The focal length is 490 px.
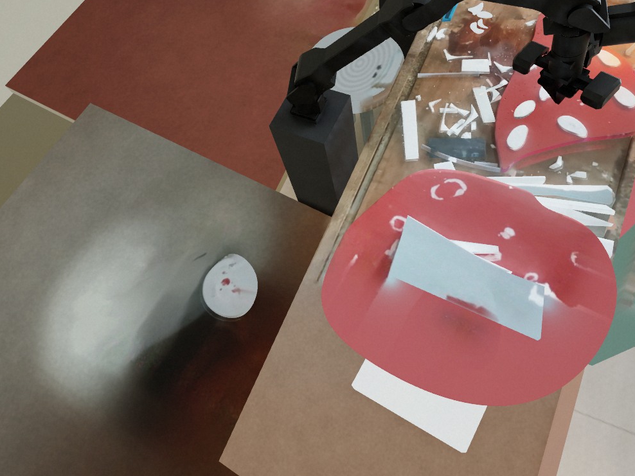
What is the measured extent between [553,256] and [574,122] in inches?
12.67

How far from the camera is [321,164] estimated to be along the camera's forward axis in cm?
116.8

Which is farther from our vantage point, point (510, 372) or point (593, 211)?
point (593, 211)

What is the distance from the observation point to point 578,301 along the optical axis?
0.79 metres

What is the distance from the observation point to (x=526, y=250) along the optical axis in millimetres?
838

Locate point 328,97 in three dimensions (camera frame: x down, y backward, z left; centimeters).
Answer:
(-32.0, -112.2, -2.5)

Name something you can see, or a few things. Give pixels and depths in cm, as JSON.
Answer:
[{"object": "red mushroom cap", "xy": [526, 367], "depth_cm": 76.4}, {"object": "white flat panel", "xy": [441, 423], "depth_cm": 76.6}, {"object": "dark rectangular slab", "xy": [466, 146], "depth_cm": 100.8}, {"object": "small square white block", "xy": [482, 68], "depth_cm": 108.4}, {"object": "white strip", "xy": [589, 207], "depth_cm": 89.3}, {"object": "pale blue-grey slab", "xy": [450, 282], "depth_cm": 81.6}]

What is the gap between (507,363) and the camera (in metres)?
0.77

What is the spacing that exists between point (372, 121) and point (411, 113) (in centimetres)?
27.0

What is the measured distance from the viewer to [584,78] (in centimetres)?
88.6

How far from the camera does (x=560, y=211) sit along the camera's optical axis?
2.984 feet

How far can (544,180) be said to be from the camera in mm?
948

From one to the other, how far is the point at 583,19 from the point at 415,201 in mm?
383

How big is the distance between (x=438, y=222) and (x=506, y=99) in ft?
1.16

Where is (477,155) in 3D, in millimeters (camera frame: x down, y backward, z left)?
(-167, -1000, -327)

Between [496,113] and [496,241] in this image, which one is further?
[496,113]

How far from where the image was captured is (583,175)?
950 millimetres

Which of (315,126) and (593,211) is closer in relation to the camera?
(593,211)
